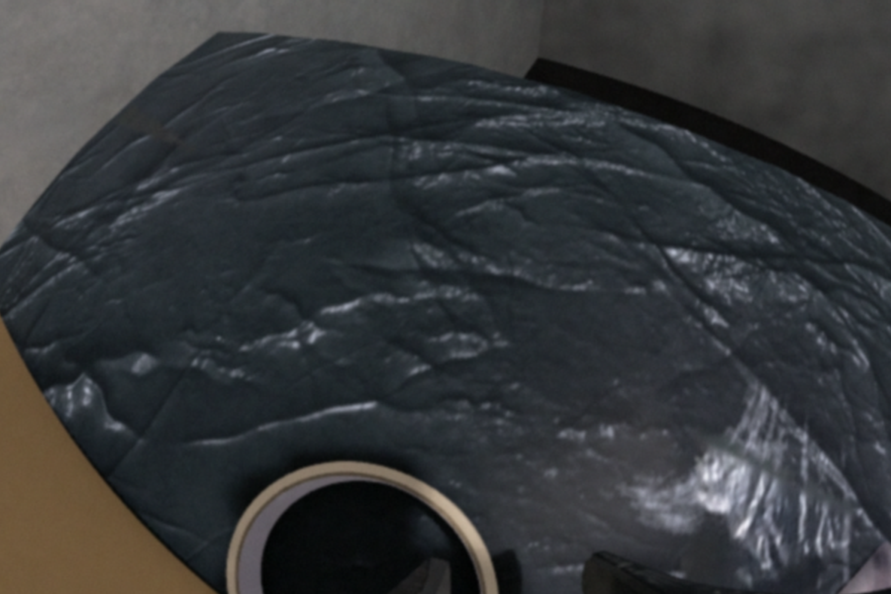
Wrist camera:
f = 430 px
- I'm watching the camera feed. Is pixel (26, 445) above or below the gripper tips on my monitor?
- Above
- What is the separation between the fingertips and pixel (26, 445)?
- Roughly 7.3 in
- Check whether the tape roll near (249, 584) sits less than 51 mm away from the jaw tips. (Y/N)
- N
